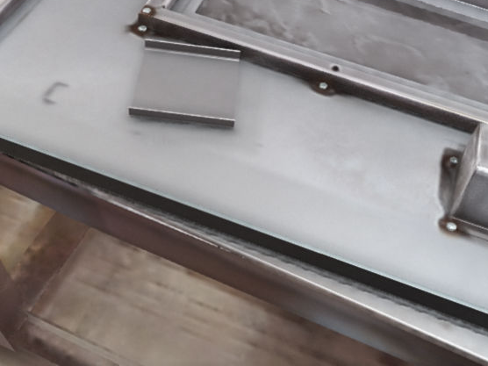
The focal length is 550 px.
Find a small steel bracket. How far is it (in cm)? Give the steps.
Position in the image: (175, 68)
Edges: (138, 77), (236, 89)
Size in pixels = √((236 - 138)² + (89 - 77)²) = 99 px
Physical size ≈ 8.0 cm
Distance from the camera = focal length · physical size / size in pixels = 550 · 8.0 / 99 = 44.4 cm
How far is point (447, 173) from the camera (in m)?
0.419
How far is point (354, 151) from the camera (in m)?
0.423
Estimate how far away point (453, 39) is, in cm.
52.5
